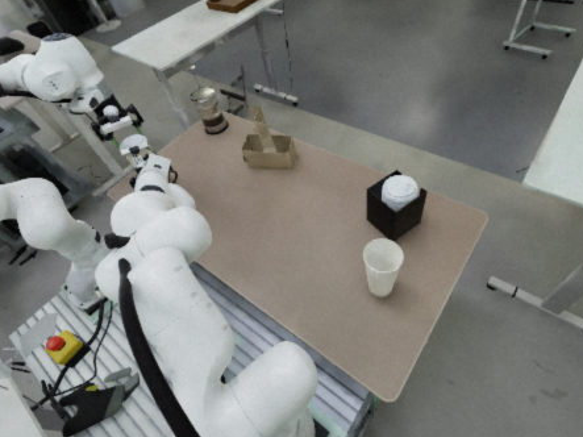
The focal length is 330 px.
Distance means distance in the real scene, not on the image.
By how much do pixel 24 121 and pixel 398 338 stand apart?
7.794ft

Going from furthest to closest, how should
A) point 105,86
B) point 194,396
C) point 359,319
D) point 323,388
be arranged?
point 105,86 > point 323,388 > point 359,319 > point 194,396

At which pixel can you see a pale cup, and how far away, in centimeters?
(390, 261), 80.9 centimeters

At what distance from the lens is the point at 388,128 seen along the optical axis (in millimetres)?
2562

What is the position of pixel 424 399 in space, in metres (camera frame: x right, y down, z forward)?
(0.594, 0.803, 1.458)

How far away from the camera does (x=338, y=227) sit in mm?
998

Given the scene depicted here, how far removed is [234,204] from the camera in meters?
1.129

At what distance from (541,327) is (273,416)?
5.301 ft

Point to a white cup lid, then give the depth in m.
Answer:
[405, 191], 0.842 m

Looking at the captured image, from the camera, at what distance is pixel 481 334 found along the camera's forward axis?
1.566 m

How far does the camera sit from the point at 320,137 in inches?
103.80

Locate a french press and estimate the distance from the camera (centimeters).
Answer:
(215,112), 132.0 centimeters

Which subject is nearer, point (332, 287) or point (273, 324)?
point (332, 287)

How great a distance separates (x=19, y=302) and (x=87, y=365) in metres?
1.588

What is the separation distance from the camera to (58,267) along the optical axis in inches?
90.26

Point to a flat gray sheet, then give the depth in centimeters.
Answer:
(38, 333), 113.6 centimeters

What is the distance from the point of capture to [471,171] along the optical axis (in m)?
2.160

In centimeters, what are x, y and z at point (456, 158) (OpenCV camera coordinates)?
(116.7, -42.4, 225.4)

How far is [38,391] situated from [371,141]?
100.69 inches

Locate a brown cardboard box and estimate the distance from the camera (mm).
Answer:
(263,144), 1102 mm

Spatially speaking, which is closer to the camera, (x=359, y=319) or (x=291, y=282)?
(x=359, y=319)

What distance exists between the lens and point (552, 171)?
3.211ft
